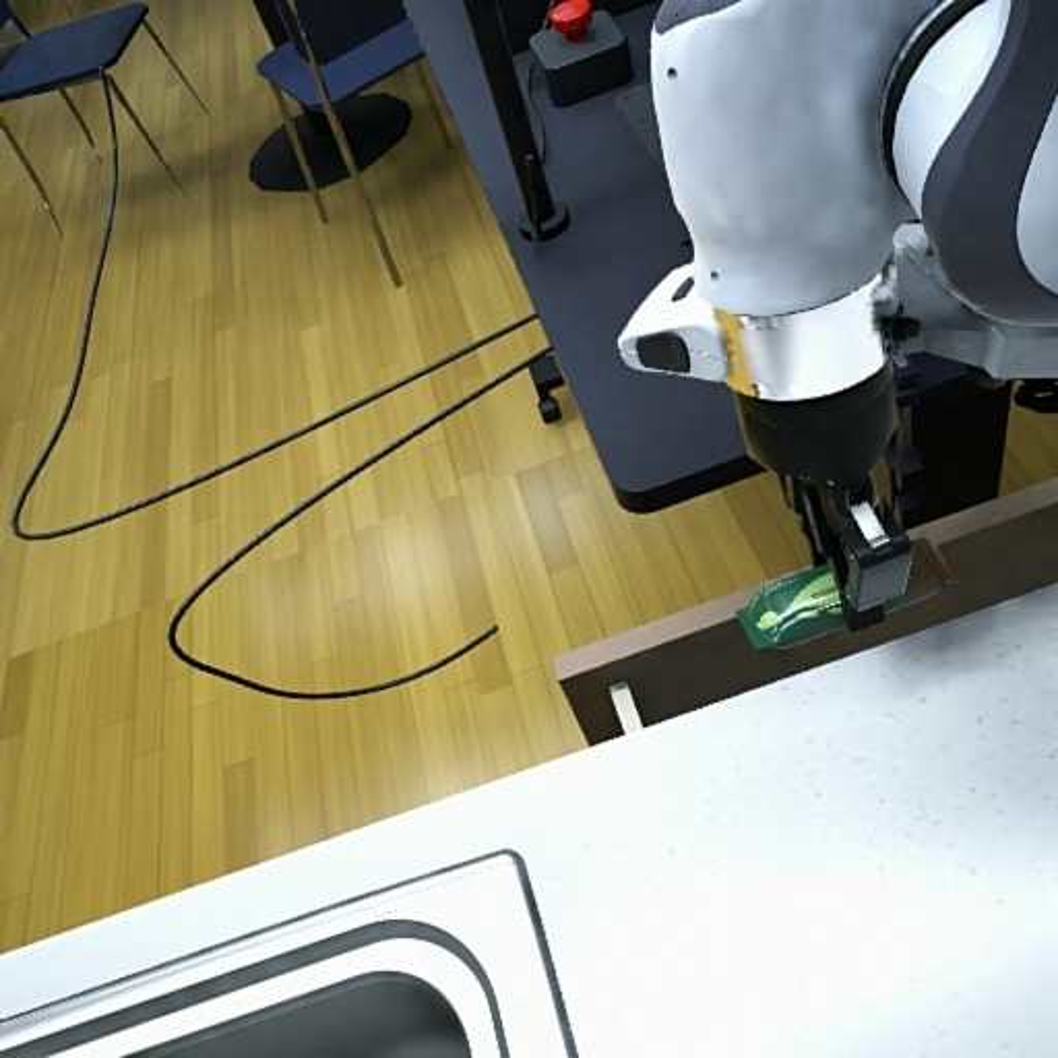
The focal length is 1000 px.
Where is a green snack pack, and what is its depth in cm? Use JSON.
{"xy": [792, 616], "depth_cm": 57.6}
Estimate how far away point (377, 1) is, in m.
2.104
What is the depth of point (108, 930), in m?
0.578
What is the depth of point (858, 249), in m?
0.414
